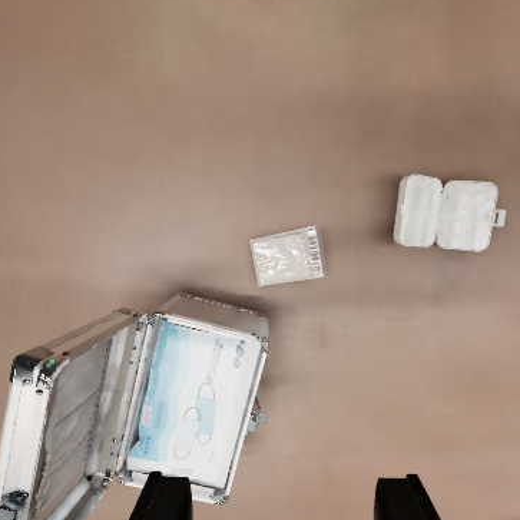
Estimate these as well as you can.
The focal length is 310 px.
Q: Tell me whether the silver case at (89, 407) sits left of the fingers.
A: yep
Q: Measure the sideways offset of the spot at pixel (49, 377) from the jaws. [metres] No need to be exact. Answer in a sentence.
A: The left-right offset of the spot at pixel (49, 377) with respect to the end effector is 0.18 m left.
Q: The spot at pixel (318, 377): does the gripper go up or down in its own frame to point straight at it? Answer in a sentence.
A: To aim directly at the spot at pixel (318, 377), the end effector must shift, in its own frame, down.
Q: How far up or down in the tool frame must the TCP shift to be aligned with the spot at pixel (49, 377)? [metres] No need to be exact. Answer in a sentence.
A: The up/down offset of the spot at pixel (49, 377) from the tool axis, in the gripper's own frame, is 0.03 m down.
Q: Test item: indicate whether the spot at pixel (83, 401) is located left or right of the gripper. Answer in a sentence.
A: To reach the spot at pixel (83, 401), the hand has to go left.
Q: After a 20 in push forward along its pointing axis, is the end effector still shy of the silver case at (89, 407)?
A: nope
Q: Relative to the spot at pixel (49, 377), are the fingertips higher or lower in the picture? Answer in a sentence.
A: The fingertips are lower in the picture.
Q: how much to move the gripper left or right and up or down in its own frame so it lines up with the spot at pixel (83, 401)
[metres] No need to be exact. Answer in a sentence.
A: The sideways and vertical offset from the gripper's axis to the spot at pixel (83, 401) is 0.22 m left and 0.12 m down.
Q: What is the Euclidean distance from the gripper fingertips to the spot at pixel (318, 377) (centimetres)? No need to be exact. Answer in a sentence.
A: The spot at pixel (318, 377) sits 44 cm from the gripper's fingertips.
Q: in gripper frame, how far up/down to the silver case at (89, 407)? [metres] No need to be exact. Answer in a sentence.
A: In the end effector's frame, the vertical correction needed to align with the silver case at (89, 407) is 0.14 m down.
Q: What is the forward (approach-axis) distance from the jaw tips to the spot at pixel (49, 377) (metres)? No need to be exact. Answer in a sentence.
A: The approach-axis offset between the TCP and the spot at pixel (49, 377) is 0.11 m.
